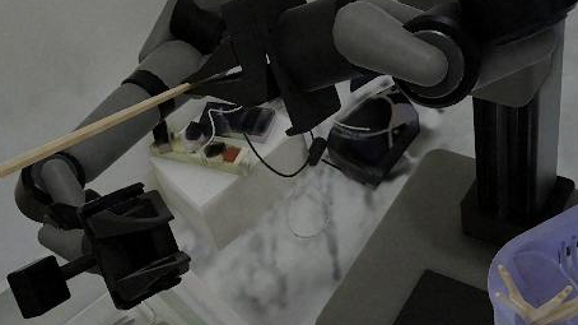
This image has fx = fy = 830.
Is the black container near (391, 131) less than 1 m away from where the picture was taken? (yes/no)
No
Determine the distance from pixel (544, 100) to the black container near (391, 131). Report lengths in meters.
About 0.69 m
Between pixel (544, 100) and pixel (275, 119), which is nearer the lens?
Pixel (544, 100)
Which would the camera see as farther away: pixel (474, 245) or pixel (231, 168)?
Pixel (231, 168)
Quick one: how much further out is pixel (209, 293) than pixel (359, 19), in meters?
About 0.53 m
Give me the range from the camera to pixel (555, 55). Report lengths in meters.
About 1.16 m
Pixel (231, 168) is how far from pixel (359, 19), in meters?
About 1.23 m
